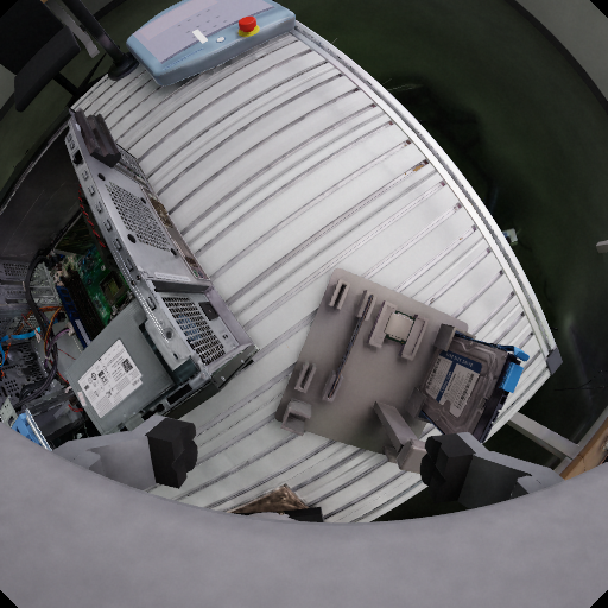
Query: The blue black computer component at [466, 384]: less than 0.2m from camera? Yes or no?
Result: No.
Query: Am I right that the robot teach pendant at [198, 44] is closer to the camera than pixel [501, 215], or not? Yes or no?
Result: Yes.
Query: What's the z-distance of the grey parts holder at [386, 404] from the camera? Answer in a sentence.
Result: The depth is 0.363m.
